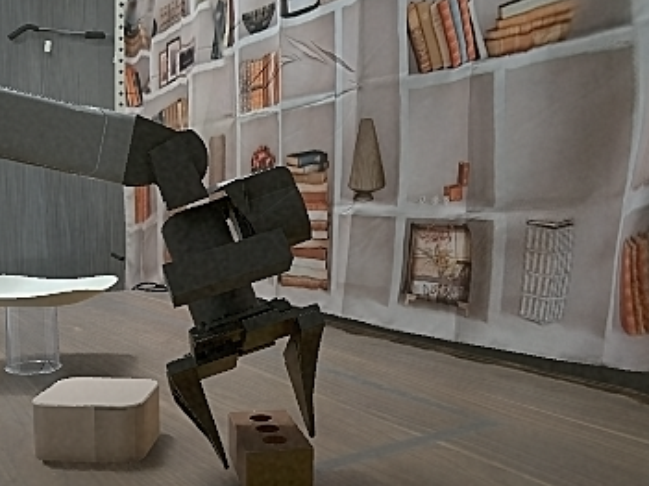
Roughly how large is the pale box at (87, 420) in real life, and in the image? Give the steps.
Real size ≈ 11.5 cm
Opposite edges: (33, 420), (158, 420)
Size in the image = 158 - 33 = 125 px
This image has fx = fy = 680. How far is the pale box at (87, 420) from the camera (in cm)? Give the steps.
Distance from the camera = focal length * real size / size in the image = 680 * 11.5 / 125 = 62.6 cm
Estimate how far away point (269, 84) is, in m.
1.389
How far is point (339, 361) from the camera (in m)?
0.989
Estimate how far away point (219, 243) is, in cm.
56.0
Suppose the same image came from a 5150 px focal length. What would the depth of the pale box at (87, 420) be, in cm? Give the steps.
Distance from the camera = focal length * real size / size in the image = 5150 * 11.5 / 125 = 473.8 cm
